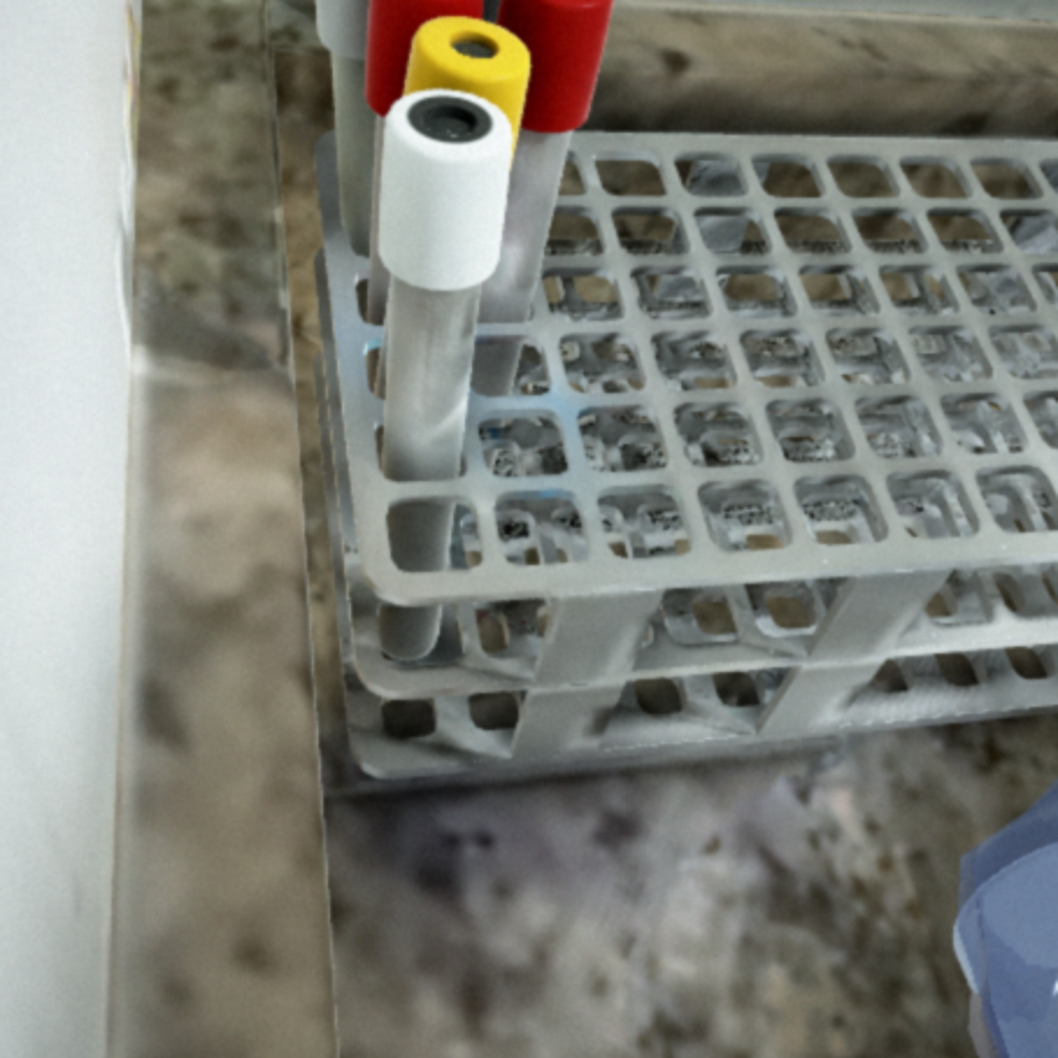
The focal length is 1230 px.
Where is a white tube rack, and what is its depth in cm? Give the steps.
Location: (982, 424)
Edge pixels: (802, 137), (802, 737)
Size in pixels = 737 - 137 = 600 px
Physical size ≈ 12.0 cm
Distance from the camera = focal length × physical size / size in pixels = 1230 × 12.0 / 600 = 24.6 cm
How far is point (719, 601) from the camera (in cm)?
25.6
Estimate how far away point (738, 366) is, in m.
0.210
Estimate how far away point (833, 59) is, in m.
0.253
